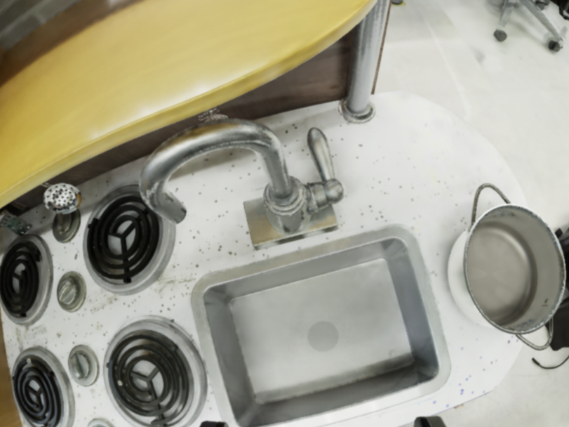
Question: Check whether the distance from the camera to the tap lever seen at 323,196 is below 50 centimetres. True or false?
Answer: True

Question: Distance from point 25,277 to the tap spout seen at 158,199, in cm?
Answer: Approx. 34.0 centimetres

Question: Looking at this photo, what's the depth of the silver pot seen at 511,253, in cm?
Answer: Approx. 31.2 centimetres

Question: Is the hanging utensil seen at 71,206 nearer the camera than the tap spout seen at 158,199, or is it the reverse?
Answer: The tap spout

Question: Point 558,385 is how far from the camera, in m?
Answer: Approx. 0.689 metres

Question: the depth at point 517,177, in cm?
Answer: Approx. 91.5 centimetres

